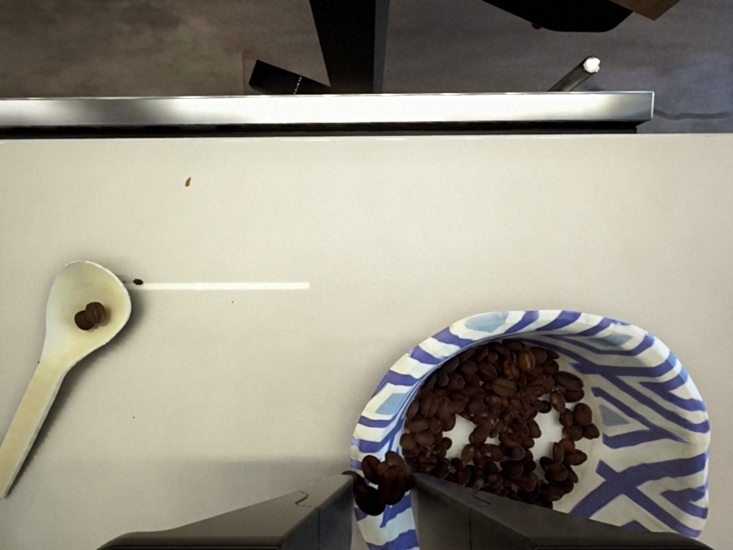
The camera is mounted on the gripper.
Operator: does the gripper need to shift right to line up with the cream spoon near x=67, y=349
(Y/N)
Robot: N
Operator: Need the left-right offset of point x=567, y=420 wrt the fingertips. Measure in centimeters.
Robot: 9.4 centimeters right
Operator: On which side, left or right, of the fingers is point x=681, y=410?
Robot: right
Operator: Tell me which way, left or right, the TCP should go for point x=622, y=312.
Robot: right
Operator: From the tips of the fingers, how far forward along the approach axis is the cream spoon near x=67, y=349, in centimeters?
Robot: 3.8 centimeters
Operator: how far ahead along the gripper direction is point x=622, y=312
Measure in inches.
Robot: 1.7 inches
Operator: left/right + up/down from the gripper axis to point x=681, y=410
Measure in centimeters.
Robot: 12.1 centimeters right and 2.0 centimeters up
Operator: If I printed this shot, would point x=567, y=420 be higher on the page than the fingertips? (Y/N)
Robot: Y
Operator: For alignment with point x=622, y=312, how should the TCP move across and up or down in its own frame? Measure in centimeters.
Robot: 12.4 centimeters right and 5.9 centimeters up
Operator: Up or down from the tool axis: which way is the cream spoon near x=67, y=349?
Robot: up
